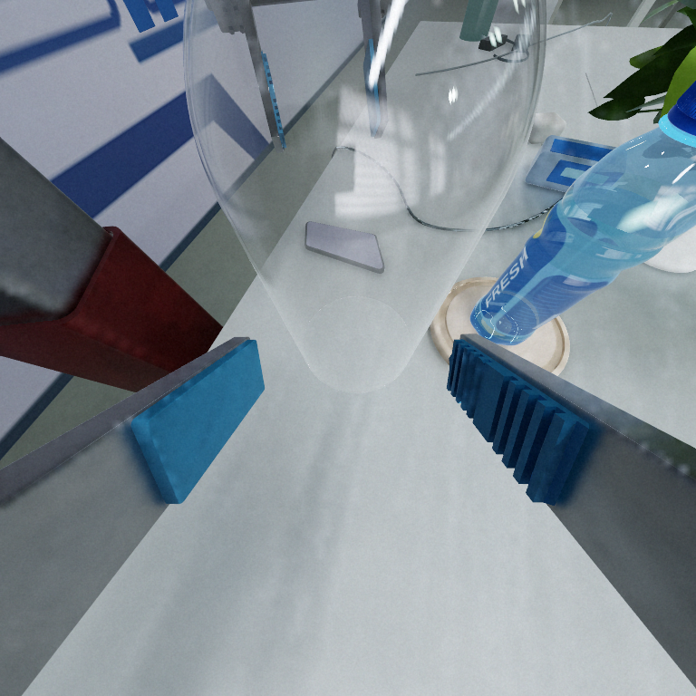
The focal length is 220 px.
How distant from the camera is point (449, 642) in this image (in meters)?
0.177

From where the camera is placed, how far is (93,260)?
0.233 meters

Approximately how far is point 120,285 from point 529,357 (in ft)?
1.575

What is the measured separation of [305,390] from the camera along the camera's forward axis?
270 millimetres

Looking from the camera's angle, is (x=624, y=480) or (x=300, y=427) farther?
(x=300, y=427)

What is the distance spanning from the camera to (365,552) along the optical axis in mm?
203

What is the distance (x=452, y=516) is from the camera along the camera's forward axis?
0.212 metres

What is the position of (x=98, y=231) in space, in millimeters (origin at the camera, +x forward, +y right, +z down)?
(241, -273, -128)

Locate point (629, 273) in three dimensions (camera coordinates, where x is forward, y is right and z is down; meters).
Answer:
(0.331, 0.424, -0.113)

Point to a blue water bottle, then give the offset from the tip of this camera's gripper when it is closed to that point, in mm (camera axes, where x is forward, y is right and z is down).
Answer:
(556, 260), offset (81, 155, -72)

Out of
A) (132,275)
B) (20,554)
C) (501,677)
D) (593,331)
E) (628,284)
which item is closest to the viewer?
(20,554)

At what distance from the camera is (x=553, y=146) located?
0.395 m

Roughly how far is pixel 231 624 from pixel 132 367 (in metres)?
0.303

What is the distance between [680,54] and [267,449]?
1.995ft

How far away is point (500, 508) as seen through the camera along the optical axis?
8.40 inches

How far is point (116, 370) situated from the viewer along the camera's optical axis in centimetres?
29.8

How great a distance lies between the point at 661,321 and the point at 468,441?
1.064 ft

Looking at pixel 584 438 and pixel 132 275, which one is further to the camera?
pixel 132 275
